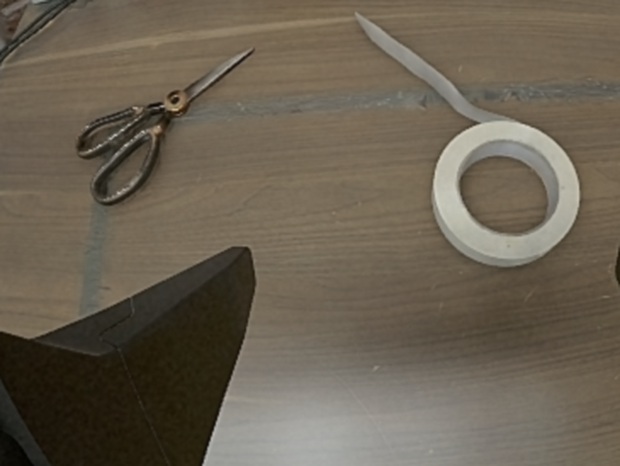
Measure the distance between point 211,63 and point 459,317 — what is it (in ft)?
1.076

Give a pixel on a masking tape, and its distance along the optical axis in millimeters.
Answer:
(462, 152), 362 millimeters

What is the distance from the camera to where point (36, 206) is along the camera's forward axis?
446 mm

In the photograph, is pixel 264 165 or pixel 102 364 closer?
pixel 102 364

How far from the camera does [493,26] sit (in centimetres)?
42.1

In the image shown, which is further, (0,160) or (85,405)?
(0,160)

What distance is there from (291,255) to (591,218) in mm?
246

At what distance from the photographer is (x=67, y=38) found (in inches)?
20.19

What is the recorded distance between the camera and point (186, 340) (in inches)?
3.24

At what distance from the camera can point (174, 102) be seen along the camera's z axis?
1.440ft

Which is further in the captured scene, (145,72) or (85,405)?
(145,72)

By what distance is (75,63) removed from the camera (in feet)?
1.626

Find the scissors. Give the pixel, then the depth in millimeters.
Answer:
[141, 116], 439 millimeters

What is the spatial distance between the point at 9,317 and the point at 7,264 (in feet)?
0.171

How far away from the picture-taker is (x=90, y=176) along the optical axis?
1.458 feet

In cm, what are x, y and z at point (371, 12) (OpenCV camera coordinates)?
(5.5, -21.7, 44.7)

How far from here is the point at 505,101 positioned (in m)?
0.395

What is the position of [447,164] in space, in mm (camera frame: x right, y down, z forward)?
(105, -52, 361)

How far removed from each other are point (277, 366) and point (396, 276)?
11.4 cm
